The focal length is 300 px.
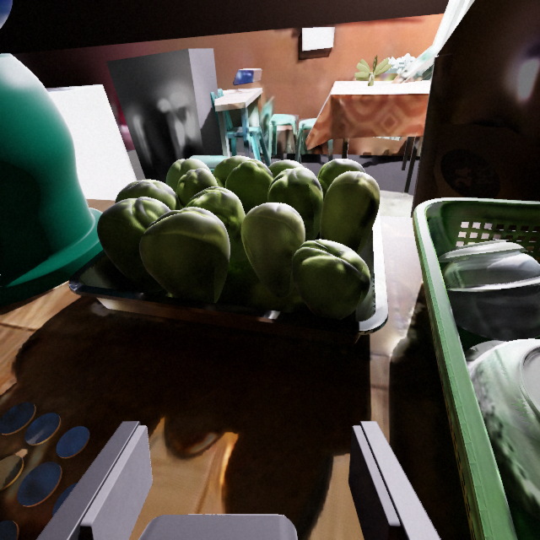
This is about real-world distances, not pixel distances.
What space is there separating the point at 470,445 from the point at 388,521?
7.9cm

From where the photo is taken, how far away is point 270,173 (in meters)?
0.40

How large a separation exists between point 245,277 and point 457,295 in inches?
9.24

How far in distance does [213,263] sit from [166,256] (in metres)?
0.04

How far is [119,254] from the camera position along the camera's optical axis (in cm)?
28.7

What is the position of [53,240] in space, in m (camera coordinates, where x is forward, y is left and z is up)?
(0.393, 0.286, 0.038)

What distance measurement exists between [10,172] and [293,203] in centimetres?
30.9

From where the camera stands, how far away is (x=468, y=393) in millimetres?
149

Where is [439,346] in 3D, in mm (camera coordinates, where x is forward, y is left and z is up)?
(180, -102, -46)

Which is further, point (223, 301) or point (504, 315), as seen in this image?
point (223, 301)

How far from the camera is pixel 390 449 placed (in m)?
0.10

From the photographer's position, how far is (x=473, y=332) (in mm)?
278

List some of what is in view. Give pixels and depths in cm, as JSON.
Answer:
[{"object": "coin", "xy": [8, 422], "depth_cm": 24.7}, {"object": "chayote", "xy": [332, 284], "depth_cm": 22.6}]

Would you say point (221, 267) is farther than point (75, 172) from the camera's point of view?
No

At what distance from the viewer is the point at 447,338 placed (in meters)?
0.18

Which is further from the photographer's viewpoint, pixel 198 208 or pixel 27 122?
pixel 27 122

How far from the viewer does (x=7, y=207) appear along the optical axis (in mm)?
337

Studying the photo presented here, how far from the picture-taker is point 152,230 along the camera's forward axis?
9.97 inches
